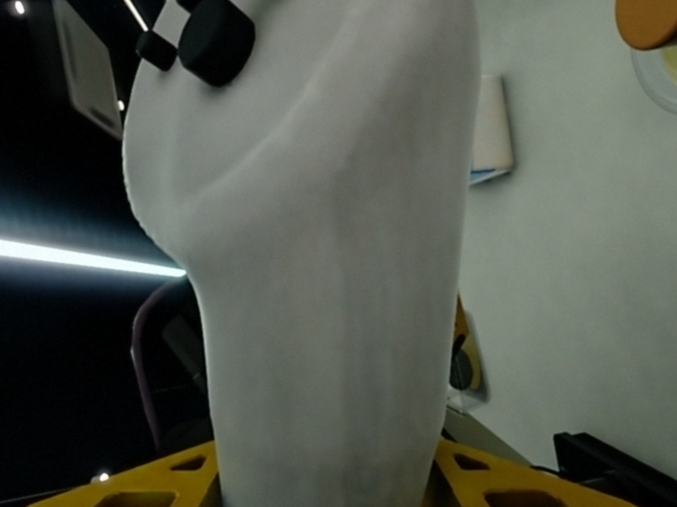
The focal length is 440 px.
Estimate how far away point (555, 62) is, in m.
0.368
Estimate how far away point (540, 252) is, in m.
0.443
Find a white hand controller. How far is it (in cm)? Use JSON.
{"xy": [298, 271], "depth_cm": 5.1}
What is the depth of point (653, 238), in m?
0.298
